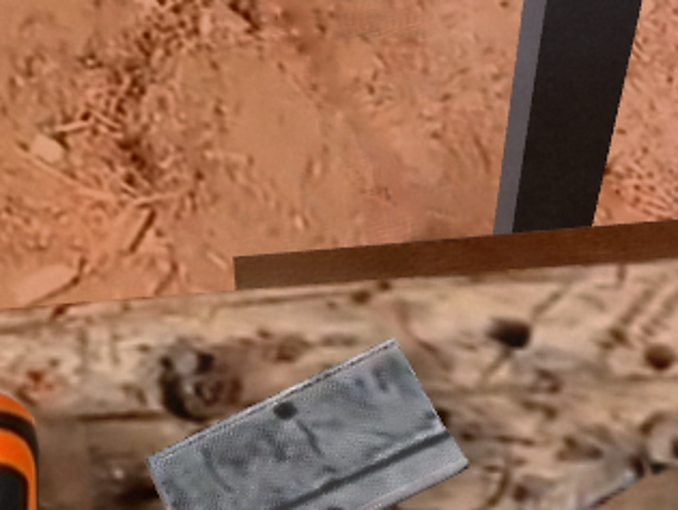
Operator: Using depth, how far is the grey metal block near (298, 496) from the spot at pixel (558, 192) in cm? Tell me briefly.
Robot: About 41.5 cm apart.
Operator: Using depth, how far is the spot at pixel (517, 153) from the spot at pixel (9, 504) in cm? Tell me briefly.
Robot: About 44.9 cm apart.
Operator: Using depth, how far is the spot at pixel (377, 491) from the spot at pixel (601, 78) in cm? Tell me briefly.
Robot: About 35.7 cm apart.
